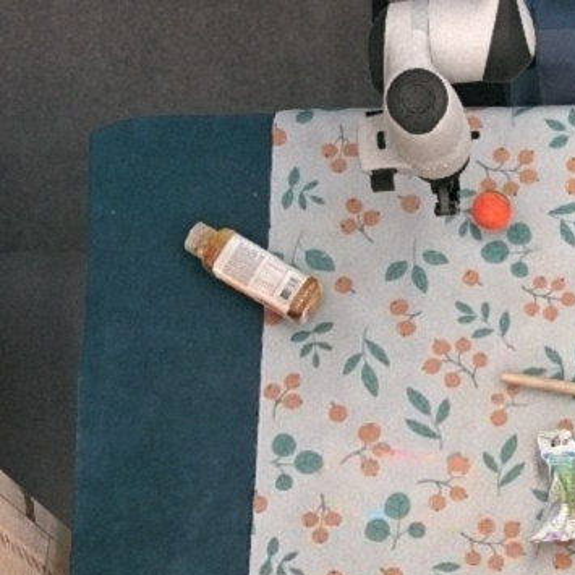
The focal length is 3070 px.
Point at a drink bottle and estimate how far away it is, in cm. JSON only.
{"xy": [282, 285], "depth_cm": 390.4}
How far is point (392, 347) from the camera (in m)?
3.941
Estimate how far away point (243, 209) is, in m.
3.987
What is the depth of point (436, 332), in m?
3.941
